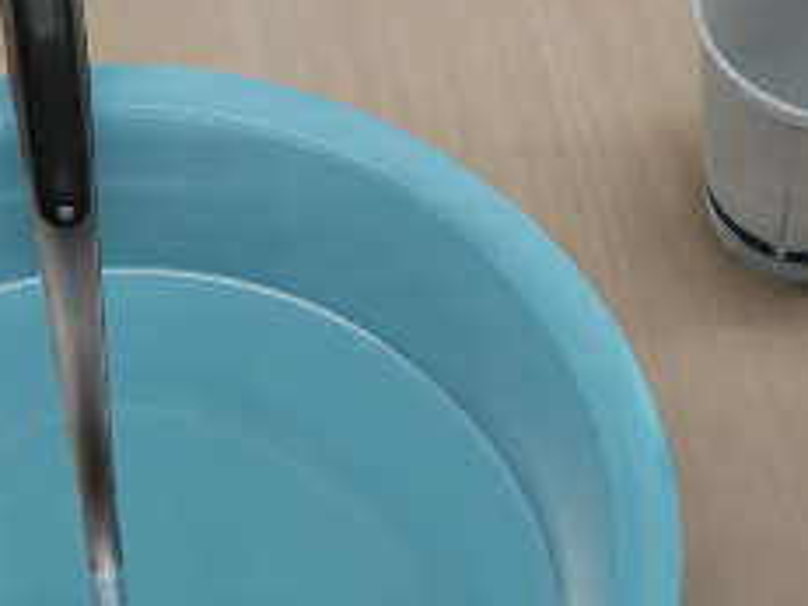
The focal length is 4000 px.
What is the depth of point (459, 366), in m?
0.99
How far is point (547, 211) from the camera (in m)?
1.09
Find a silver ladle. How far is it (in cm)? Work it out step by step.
Location: (61, 29)
Edge pixels: (31, 214), (97, 206)
Apparent size = sqrt((97 - 31)^2 + (214 - 206)^2) = 66 px
True size ≈ 1.6 cm
Depth = focal length * true size / apparent size = 4000 * 1.6 / 66 = 97.0 cm
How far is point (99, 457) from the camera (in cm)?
97.6
